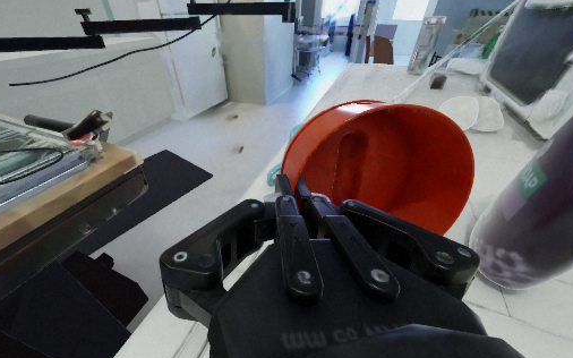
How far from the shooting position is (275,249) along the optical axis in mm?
91

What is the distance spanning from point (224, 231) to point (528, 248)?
0.685ft

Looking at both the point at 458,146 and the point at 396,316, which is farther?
the point at 458,146

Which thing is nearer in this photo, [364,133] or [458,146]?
[458,146]

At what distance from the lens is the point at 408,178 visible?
21.7 cm

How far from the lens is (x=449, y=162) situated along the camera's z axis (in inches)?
6.79

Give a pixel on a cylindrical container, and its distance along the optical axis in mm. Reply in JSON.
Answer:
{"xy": [428, 23], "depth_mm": 717}

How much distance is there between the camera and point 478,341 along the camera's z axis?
0.135ft

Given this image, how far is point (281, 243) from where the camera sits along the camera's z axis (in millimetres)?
86

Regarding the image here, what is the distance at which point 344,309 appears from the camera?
71 millimetres

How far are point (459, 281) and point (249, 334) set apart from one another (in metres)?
0.082

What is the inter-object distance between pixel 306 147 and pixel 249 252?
0.073m

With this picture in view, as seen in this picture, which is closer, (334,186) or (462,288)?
(462,288)

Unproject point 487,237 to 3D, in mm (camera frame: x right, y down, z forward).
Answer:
(165, 49, 209)

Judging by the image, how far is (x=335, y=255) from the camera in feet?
0.304

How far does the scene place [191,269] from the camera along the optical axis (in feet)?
0.240

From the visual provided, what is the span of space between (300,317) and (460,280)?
67 millimetres

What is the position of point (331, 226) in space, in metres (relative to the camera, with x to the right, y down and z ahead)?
(0.018, 0.020, 0.099)

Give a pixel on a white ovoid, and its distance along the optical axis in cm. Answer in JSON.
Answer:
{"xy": [477, 116], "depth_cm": 41.9}
